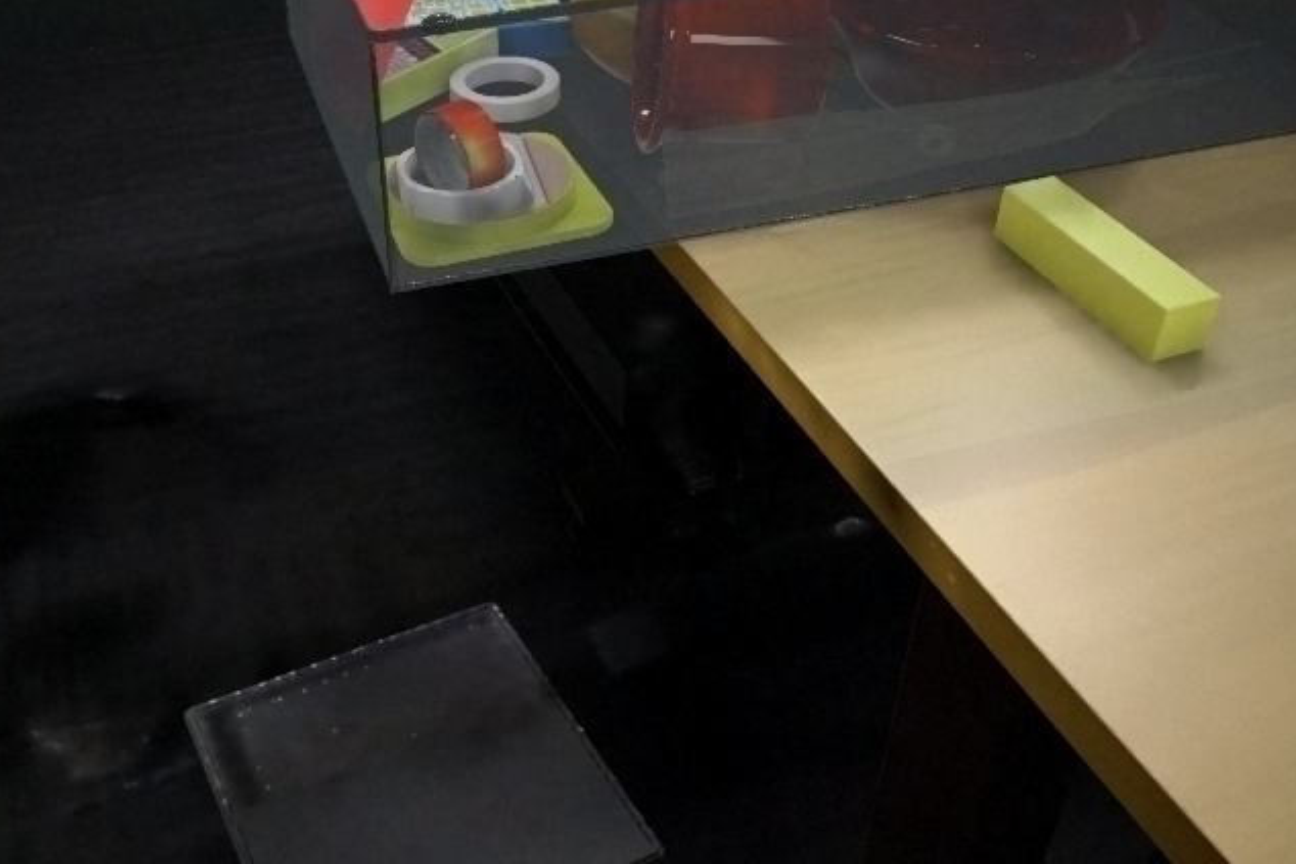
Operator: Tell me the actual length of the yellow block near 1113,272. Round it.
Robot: I'd guess 0.10 meters.
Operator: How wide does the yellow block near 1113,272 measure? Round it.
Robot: I'd estimate 0.04 meters.
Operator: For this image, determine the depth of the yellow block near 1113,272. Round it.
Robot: Looks like 0.50 meters.
